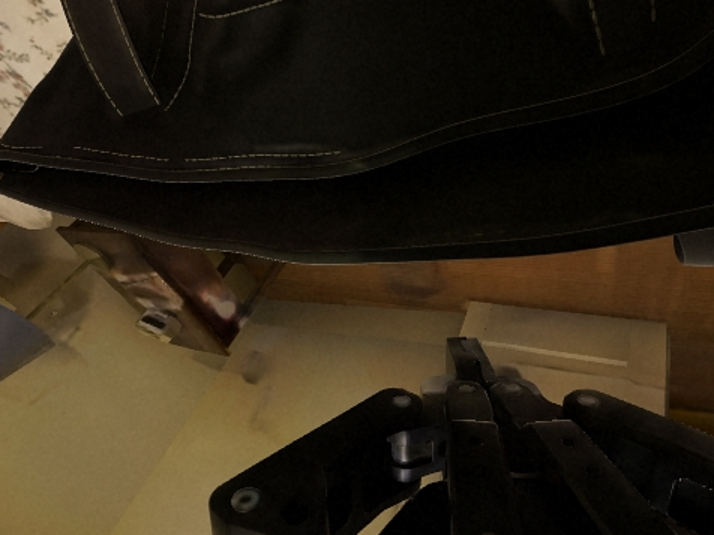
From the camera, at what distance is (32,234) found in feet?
5.182

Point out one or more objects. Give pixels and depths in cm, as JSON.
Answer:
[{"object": "alarm clock", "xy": [150, 327], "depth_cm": 160.0}]

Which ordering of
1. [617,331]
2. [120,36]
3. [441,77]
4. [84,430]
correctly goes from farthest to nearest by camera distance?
[84,430], [617,331], [120,36], [441,77]

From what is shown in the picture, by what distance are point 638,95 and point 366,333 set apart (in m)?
1.996

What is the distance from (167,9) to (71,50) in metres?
0.085

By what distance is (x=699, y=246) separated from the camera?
180 millimetres

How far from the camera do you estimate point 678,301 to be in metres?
1.446

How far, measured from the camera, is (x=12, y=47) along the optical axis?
0.652 metres

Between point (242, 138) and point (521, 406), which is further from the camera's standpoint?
point (242, 138)

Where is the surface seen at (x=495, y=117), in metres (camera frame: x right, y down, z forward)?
(0.051, -0.054, 0.167)

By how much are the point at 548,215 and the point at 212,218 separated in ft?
0.589

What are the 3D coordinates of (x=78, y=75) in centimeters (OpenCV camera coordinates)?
(-17.2, -11.8, 30.2)

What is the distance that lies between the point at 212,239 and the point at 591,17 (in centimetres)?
18.2

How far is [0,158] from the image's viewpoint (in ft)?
0.978

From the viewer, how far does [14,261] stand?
5.044ft

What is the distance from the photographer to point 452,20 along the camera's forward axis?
18.7 centimetres

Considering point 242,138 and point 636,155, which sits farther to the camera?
point 242,138

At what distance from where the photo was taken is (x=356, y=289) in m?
2.163
